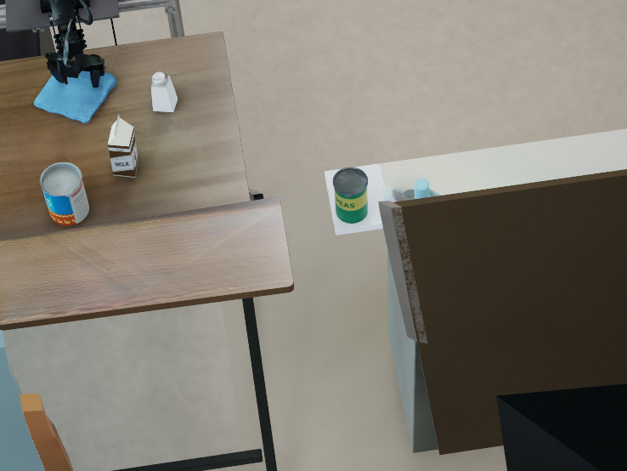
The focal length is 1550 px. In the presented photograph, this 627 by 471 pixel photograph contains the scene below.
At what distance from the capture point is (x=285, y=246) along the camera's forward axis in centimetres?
232.1

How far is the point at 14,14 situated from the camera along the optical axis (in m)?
2.761

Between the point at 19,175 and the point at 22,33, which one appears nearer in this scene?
the point at 19,175

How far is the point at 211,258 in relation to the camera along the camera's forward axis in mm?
2314

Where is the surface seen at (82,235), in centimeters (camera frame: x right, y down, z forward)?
(-34.9, 0.1, 235.0)

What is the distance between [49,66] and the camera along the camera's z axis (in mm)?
2615

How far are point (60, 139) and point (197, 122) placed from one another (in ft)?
0.753

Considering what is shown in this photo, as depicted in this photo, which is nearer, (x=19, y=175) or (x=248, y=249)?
(x=248, y=249)

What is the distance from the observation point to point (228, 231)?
234.2cm

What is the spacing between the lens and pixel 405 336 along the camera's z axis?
9.309 feet

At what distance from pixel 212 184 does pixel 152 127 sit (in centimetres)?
16.3

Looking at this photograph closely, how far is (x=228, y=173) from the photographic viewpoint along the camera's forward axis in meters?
2.534

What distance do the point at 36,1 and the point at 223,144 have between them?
48.4 centimetres

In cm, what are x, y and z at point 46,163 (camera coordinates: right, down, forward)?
(-44.1, -11.8, 256.4)

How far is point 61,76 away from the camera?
2.566m

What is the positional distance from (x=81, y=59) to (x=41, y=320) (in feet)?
1.715

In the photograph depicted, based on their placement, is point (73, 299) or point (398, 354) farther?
point (398, 354)
